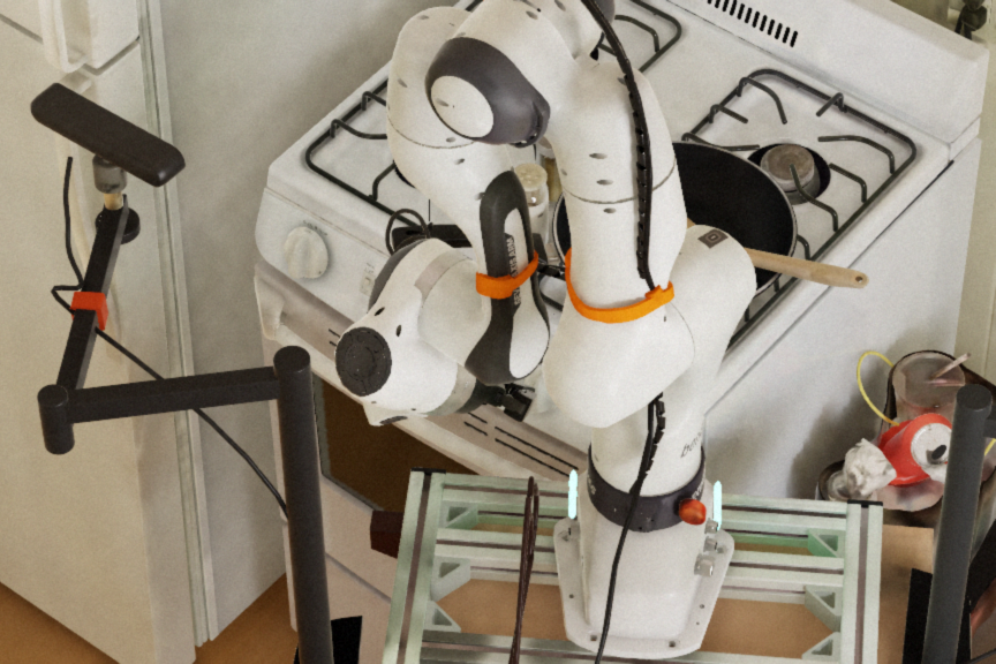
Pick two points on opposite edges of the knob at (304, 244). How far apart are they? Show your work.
Physical size: about 5.9 cm
Endpoints: (303, 227), (307, 277)
Size in pixels = sqrt((307 - 303)^2 + (277 - 227)^2) = 50 px
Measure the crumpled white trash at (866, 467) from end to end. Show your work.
Physical size: about 5.4 cm
Endpoints: (846, 483), (884, 454)
Size in pixels = sqrt((884 - 846)^2 + (483 - 454)^2) = 48 px
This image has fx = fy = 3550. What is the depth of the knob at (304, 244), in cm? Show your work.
Distance = focal length * physical size / size in pixels = 3550 * 5.9 / 50 = 418.9 cm
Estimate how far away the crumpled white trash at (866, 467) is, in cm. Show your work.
Distance = focal length * physical size / size in pixels = 3550 * 5.4 / 48 = 399.4 cm
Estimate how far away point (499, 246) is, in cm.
346.2
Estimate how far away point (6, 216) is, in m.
4.201
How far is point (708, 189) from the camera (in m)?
3.999
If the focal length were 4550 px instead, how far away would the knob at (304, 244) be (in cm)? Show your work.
Distance = focal length * physical size / size in pixels = 4550 * 5.9 / 50 = 536.9 cm
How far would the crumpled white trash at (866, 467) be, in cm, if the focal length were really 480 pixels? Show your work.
Distance = focal length * physical size / size in pixels = 480 * 5.4 / 48 = 54.0 cm
